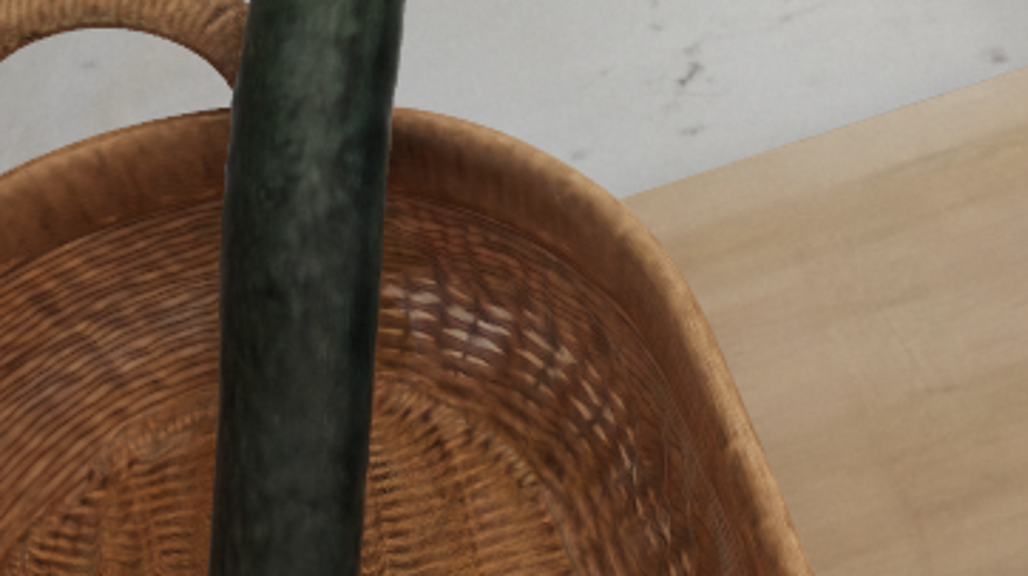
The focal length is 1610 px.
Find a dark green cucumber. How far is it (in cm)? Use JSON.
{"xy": [310, 245], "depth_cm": 37.7}
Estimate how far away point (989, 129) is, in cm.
49.0
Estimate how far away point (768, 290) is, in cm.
47.0
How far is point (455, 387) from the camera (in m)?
0.457
